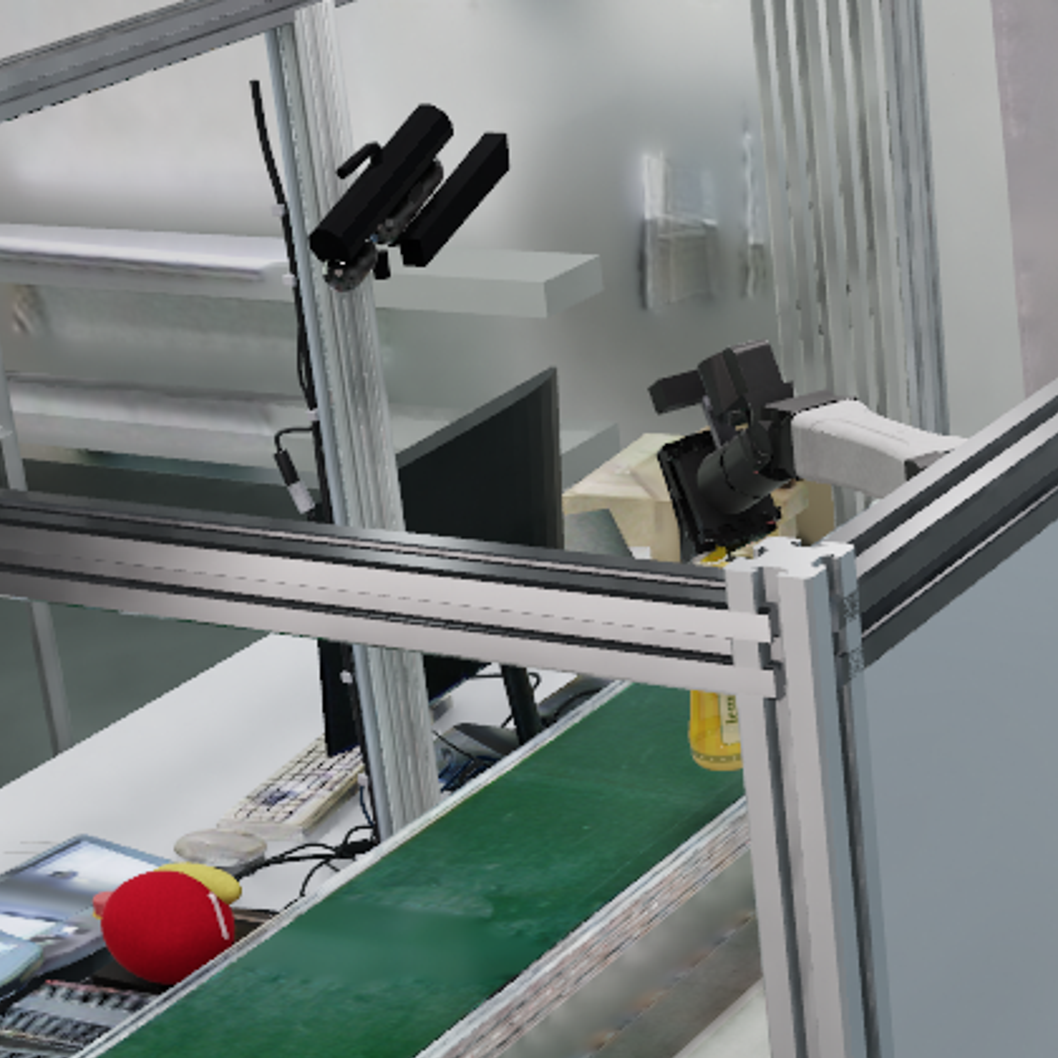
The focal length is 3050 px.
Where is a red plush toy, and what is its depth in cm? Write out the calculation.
Location: (180, 938)
Endpoints: (116, 957), (232, 876)
Apparent size = sqrt((232 - 116)^2 + (957 - 876)^2) = 141 px
Actual size: about 14.3 cm
Depth = focal length * actual size / apparent size = 3050 * 14.3 / 141 = 309.3 cm
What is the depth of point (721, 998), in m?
2.951
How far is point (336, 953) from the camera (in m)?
2.661
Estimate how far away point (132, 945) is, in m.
3.104
